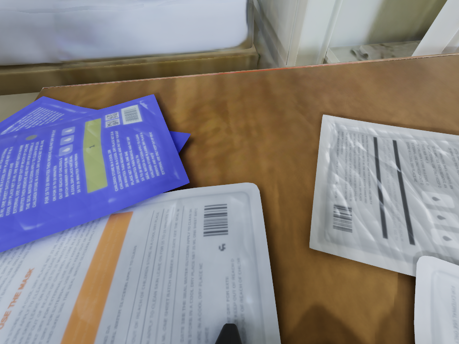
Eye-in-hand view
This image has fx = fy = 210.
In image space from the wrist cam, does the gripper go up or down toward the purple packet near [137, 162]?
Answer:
Up
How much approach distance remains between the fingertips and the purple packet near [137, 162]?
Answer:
About 7.3 cm
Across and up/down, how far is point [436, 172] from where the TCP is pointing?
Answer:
Right by 14.2 cm / up by 5.3 cm
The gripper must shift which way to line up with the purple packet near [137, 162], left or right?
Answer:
Left
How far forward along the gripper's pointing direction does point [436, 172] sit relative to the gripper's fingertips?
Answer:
About 7.6 cm
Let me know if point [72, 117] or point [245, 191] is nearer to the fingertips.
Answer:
Point [245, 191]
